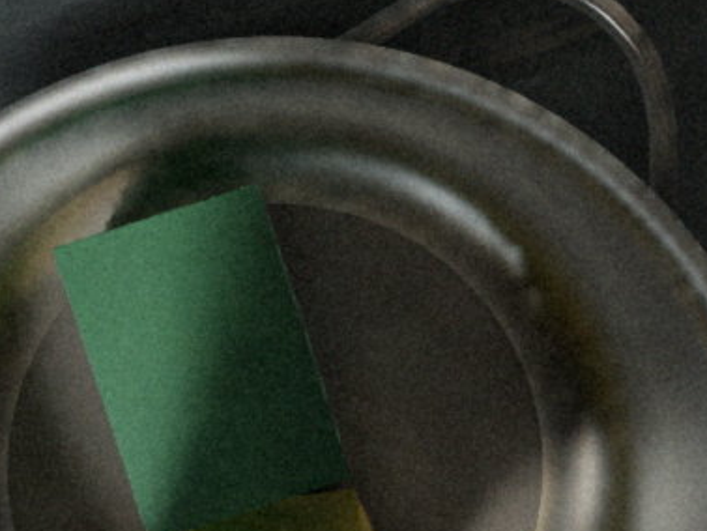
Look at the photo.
Tell me the distance from the viewpoint to the green block seen at column 240, row 438.
The green block seen at column 240, row 438 appears at a camera distance of 5.7 inches.
Tell me the distance from the viewpoint to the surface at column 34, row 356.
The surface at column 34, row 356 appears at a camera distance of 7.1 inches.
Tell me the distance from the viewpoint to the surface at column 543, row 62.
The surface at column 543, row 62 appears at a camera distance of 7.2 inches.
Tell me the distance from the viewpoint to the surface at column 466, row 223.
The surface at column 466, row 223 appears at a camera distance of 7.2 inches.
Tell me the distance from the viewpoint to the surface at column 691, row 85.
The surface at column 691, row 85 appears at a camera distance of 7.3 inches.
Tell me the distance from the viewpoint to the surface at column 133, row 171.
The surface at column 133, row 171 appears at a camera distance of 7.0 inches.
